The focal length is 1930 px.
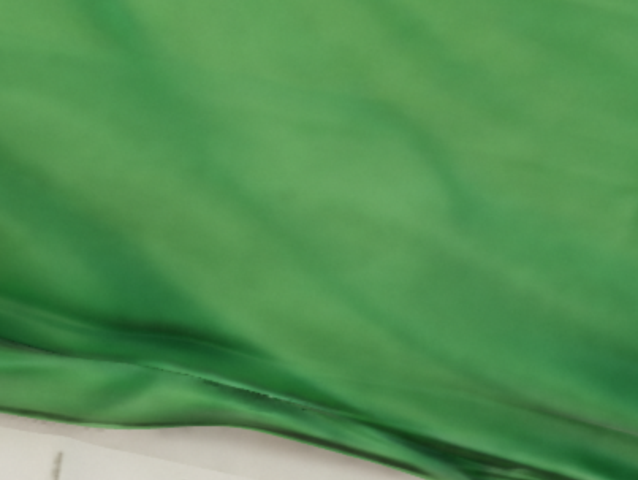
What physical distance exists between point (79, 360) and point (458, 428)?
14.6 centimetres

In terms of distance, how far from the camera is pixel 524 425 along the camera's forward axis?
2.422 ft

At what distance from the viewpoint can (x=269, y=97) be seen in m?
0.638

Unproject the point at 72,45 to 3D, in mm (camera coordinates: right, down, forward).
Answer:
(-80, -63, 625)

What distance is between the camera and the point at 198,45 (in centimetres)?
62.6

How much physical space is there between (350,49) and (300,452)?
0.176 m

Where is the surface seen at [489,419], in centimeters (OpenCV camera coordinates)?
(6.5, 6.8, 73.5)

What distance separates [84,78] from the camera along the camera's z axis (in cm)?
63.3

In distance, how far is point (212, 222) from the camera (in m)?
0.677

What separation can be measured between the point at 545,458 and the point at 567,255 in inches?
3.42

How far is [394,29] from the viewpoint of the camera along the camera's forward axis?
0.625 metres

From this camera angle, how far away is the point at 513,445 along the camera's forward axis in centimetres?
73.6

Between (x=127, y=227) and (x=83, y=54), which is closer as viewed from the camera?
(x=83, y=54)

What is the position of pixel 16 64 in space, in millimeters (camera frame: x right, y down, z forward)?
(-98, -57, 631)

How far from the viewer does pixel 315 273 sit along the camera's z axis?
27.31 inches

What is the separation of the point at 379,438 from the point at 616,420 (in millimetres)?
89

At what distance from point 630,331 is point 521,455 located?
0.063 m

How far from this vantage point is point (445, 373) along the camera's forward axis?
0.721m

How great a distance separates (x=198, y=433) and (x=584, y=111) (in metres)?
0.194
